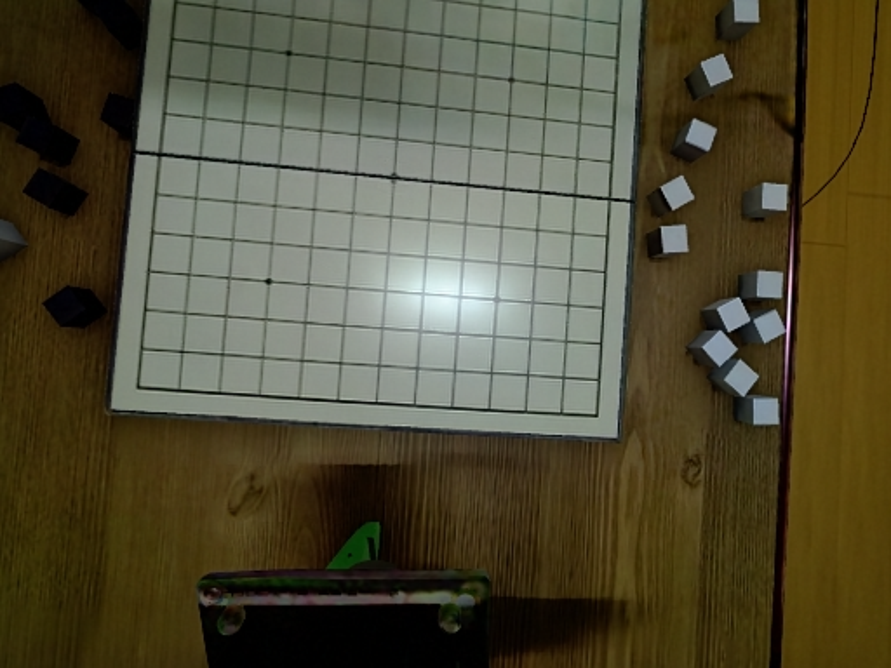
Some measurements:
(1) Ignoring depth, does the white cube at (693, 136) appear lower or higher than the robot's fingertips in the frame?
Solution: Higher
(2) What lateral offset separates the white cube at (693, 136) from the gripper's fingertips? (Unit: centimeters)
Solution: Right 11.0 cm
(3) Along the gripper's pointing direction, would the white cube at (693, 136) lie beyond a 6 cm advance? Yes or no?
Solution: Yes
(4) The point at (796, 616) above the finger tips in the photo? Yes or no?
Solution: No
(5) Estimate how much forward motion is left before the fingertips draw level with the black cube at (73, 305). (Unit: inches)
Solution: 1.6 in
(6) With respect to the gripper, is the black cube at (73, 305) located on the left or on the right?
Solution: Left
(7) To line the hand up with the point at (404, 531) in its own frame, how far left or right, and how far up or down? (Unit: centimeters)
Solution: Left 0.8 cm, down 2.5 cm
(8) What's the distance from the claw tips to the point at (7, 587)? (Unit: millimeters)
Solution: 160 mm
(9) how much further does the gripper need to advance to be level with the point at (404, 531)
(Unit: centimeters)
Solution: 2.2 cm
